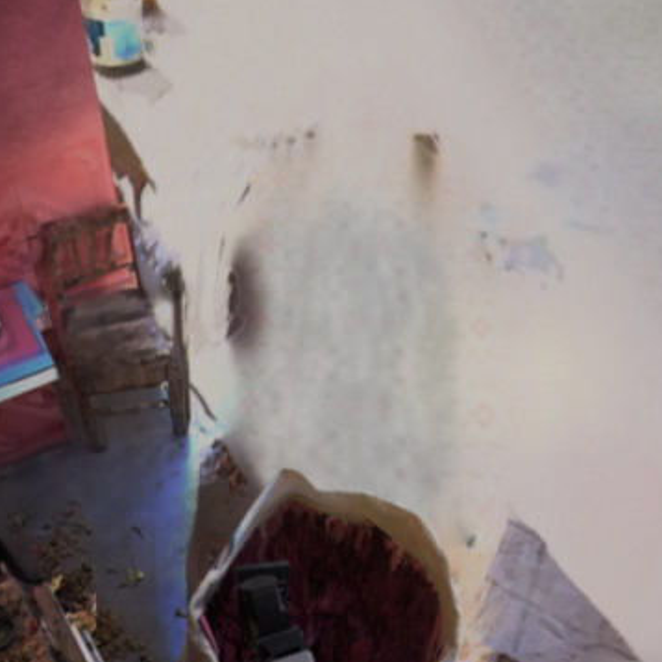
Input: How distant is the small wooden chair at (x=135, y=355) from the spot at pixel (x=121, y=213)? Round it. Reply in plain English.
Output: About 0.4 m apart.
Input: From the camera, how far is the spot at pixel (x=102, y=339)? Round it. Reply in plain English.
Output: Somewhere near 2.8 m.
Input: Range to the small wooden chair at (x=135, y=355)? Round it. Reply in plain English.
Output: I'd estimate 2.7 m.
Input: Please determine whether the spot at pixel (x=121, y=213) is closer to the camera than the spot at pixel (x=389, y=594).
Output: No
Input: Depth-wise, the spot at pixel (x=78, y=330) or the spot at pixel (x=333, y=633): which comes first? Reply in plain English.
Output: The spot at pixel (x=333, y=633) is in front.
